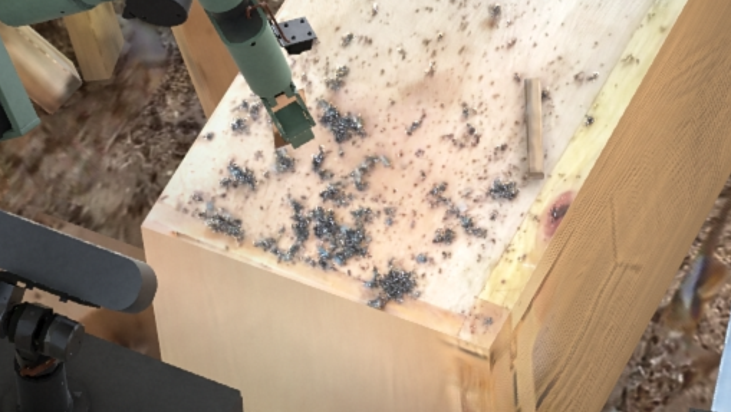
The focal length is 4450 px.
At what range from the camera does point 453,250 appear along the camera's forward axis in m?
4.06

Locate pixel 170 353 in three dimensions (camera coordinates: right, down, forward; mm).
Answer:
(-187, 142, 4259)

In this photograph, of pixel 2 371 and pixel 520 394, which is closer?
pixel 2 371

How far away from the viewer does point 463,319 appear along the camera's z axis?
4013mm

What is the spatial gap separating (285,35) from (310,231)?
194 mm

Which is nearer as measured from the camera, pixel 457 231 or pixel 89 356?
pixel 89 356

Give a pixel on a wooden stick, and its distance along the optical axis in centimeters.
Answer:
[532, 164], 410.4 centimeters

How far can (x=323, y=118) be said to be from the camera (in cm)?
415.8

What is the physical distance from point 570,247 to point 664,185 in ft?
0.90

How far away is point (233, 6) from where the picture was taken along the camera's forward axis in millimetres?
3905

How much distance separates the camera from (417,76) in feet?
13.74

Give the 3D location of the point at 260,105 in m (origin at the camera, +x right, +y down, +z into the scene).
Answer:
(-0.098, -0.094, 4.170)

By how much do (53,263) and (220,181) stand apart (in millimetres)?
686

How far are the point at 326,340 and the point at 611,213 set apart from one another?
31.9 cm

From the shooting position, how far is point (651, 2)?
4.23m

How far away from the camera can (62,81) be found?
4.68m

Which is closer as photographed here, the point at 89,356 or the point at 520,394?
the point at 89,356

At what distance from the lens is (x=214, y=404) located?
140.13 inches
